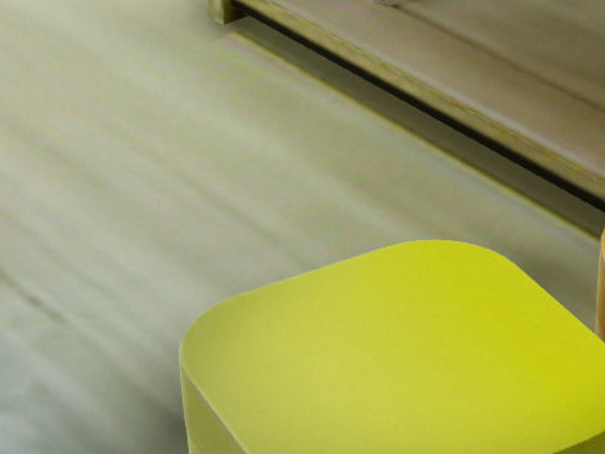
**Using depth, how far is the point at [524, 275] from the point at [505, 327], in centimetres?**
1.3 cm

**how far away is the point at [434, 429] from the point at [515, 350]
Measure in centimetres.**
2.1 cm

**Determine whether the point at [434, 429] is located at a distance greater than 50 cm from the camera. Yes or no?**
No

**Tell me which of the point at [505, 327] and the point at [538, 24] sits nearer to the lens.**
The point at [505, 327]

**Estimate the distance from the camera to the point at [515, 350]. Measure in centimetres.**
23.1 cm

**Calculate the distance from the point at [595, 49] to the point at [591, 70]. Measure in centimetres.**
1.1 cm

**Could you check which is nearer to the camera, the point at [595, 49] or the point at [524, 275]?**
The point at [524, 275]

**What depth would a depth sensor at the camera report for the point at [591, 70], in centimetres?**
36.1 cm

